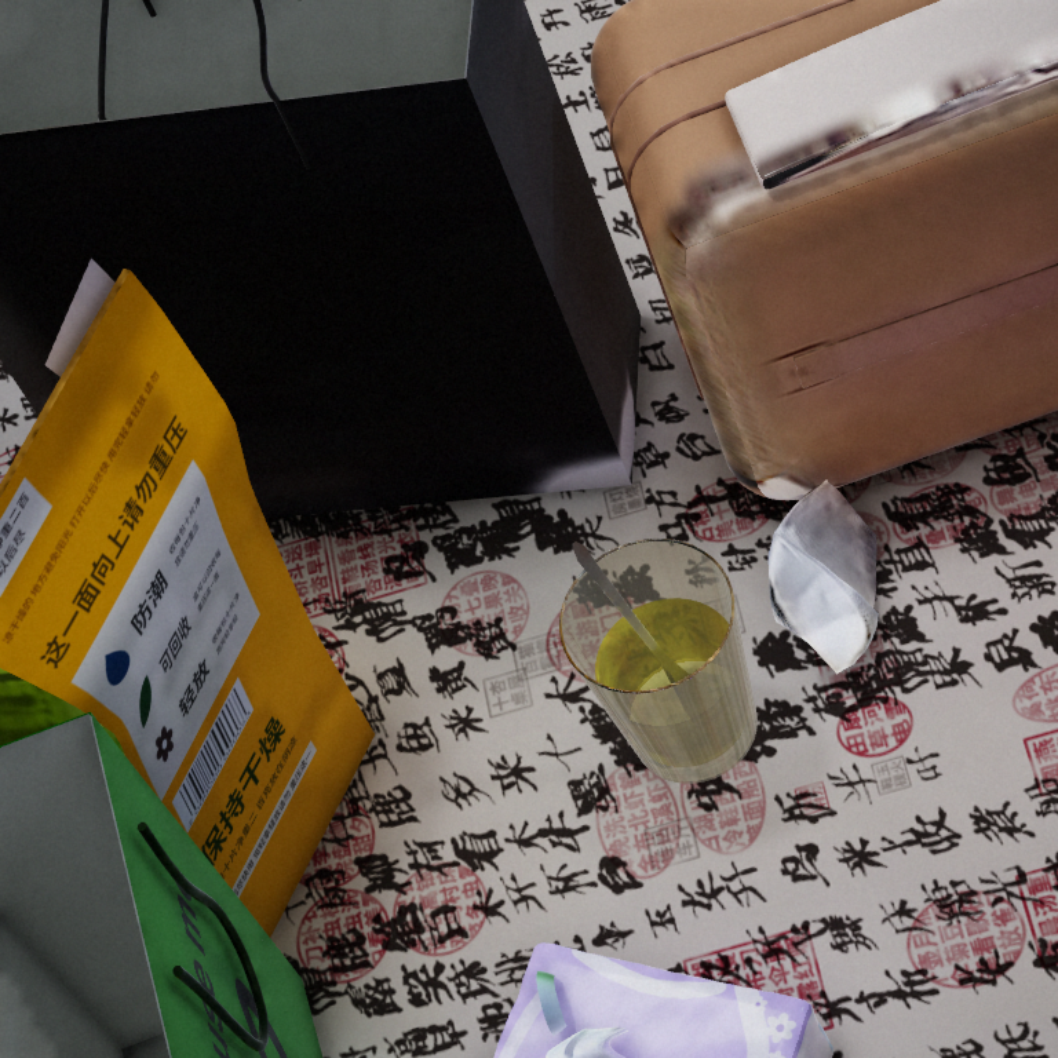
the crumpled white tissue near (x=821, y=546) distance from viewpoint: 1.51 m
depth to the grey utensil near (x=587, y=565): 1.42 m
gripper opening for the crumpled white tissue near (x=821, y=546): 0.06 m
